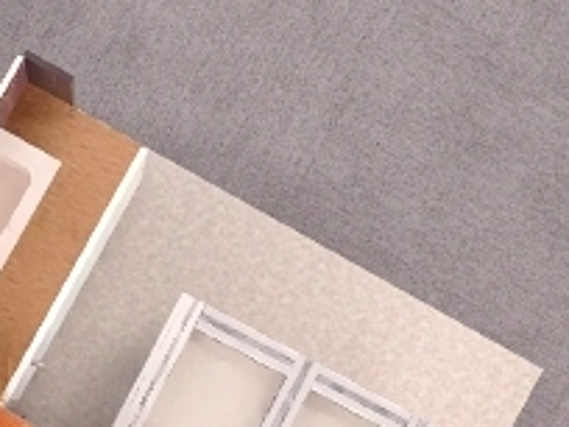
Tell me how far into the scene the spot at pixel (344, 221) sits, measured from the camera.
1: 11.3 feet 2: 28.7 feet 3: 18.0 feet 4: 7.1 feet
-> 1
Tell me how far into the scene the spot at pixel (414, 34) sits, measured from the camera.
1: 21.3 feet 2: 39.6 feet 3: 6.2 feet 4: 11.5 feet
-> 4
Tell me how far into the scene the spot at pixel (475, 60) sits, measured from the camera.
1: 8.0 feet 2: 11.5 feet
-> 2
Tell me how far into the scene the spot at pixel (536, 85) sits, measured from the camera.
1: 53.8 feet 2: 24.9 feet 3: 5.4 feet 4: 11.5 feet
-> 4
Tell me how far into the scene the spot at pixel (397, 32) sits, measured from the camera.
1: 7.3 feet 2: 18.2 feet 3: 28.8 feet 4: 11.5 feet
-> 4
